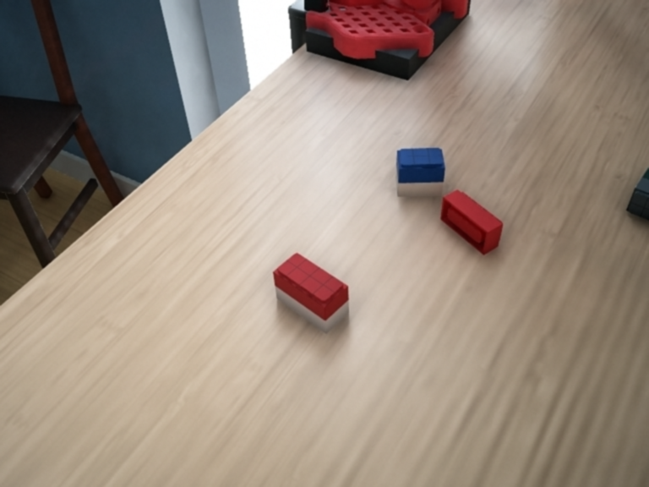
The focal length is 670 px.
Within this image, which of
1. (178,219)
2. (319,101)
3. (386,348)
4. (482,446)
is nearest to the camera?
(482,446)

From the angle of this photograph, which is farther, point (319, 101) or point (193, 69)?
point (193, 69)

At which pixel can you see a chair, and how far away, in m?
(43,136), 1.155 m

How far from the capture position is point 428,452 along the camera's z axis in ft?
0.85

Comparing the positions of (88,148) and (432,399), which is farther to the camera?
(88,148)

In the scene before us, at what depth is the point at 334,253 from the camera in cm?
33.3

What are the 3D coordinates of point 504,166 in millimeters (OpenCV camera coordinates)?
(100, -43, 374)

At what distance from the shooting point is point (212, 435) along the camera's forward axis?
0.27 meters

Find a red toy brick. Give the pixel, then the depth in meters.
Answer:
(464, 216), 0.331 meters

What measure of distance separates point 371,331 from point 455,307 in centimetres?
4.1

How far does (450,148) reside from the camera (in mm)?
386

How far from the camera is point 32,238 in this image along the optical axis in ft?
3.86

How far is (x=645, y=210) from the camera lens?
0.34 meters

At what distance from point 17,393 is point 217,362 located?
0.279ft

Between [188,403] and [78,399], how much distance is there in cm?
4.7

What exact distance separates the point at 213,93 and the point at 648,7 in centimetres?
85.1

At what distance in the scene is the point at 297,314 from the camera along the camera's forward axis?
0.31 meters

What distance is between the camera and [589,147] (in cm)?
38.2

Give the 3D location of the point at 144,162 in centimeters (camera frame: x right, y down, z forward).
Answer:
(-35.9, -16.1, 134.4)
